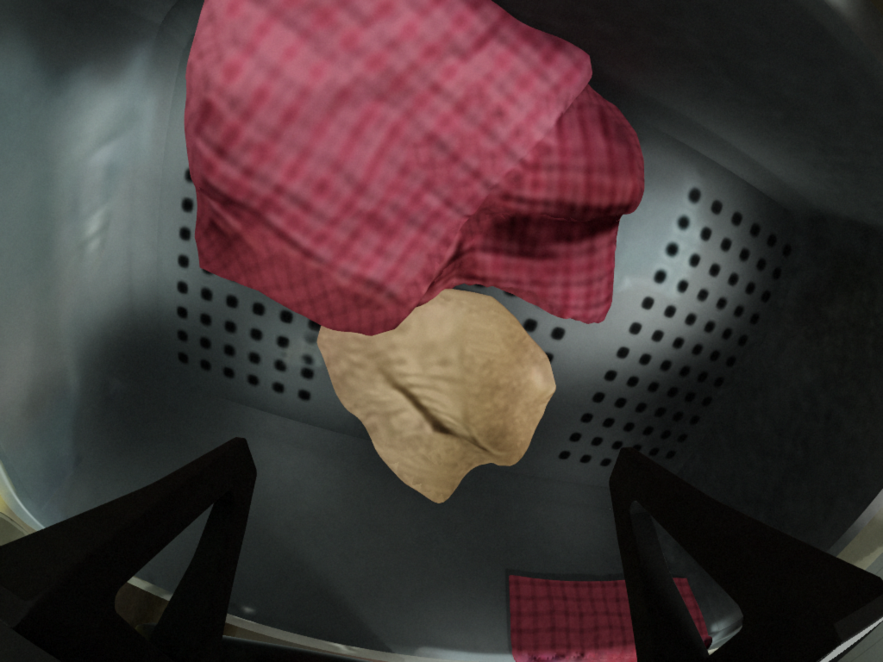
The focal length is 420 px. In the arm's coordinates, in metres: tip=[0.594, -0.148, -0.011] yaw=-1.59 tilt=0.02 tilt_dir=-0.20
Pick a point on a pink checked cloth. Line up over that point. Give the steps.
Pink checked cloth: at (322, 138)
Going straight down, the gripper lands at: (435, 370)
Error right in the image: about -0.028 m
Error up in the image: about 0.077 m
Image right, in the arm's axes = (cos(yaw), sin(yaw)) = (cos(-1.59), sin(-1.59)) = (-0.019, -1.000)
Image up, in the arm's axes = (-sin(yaw), cos(yaw)) = (1.000, -0.019)
Move = error right * image right + error up * image up = -0.028 * (-0.019, -1.000) + 0.077 * (1.000, -0.019) = (0.078, 0.027) m
Target = tip + move = (0.594, -0.148) + (0.078, 0.027) = (0.672, -0.121) m
Length of the move = sqrt(0.078^2 + 0.027^2) = 0.083 m
Lined up to begin with (within 0.02 m)? 0.083 >= 0.02, so no
